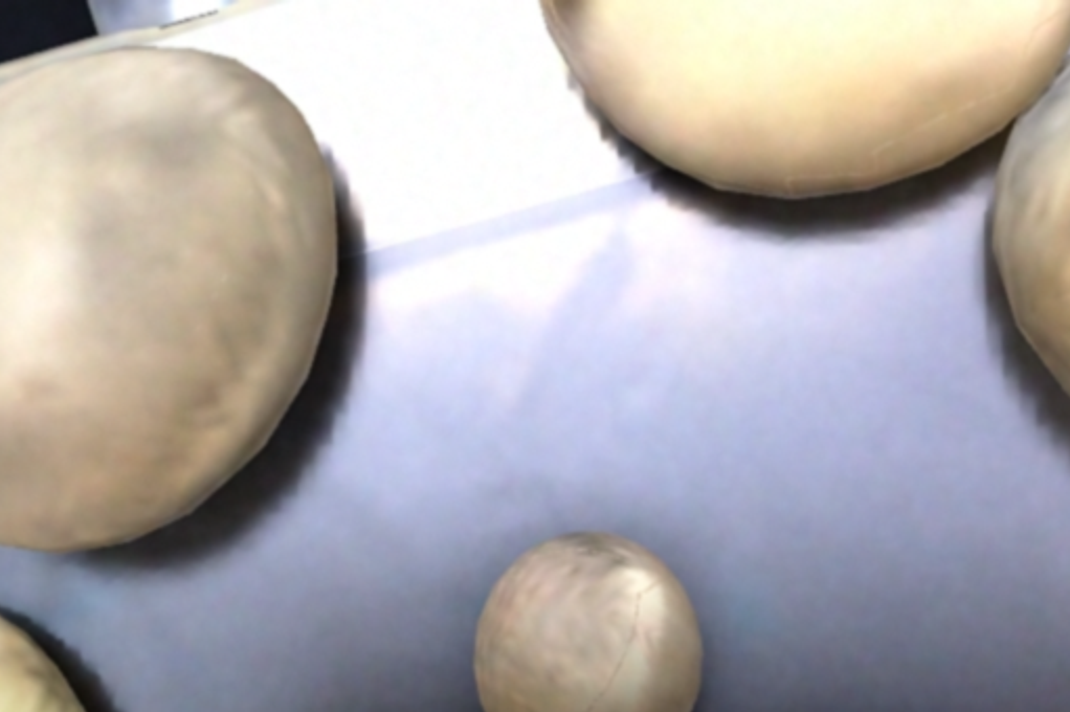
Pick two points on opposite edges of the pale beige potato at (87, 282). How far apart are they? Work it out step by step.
Real span: about 3.5 cm
Edge pixels: (5, 84), (184, 514)
Span in the image = sqrt((184 - 5)^2 + (514 - 84)^2) = 466 px
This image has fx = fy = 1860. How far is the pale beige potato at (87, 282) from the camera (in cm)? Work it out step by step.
Distance from the camera = focal length * real span / span in the image = 1860 * 3.5 / 466 = 14.0 cm
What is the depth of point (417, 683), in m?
0.175
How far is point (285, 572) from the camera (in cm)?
17.2
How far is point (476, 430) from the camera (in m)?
0.169
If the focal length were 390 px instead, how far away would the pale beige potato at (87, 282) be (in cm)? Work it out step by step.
Distance from the camera = focal length * real span / span in the image = 390 * 3.5 / 466 = 2.9 cm
